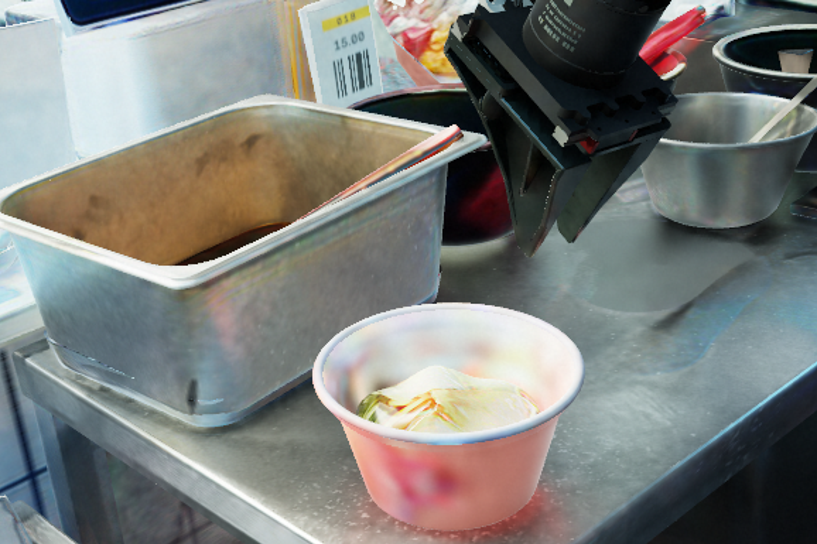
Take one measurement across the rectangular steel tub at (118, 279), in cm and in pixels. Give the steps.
Real size: about 33.3 cm
Edges: (44, 333), (446, 182)
Size in the image = sqrt((446 - 44)^2 + (333 - 182)^2) = 429 px
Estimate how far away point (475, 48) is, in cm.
60.4
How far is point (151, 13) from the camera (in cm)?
100.7
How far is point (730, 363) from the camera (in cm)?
88.5
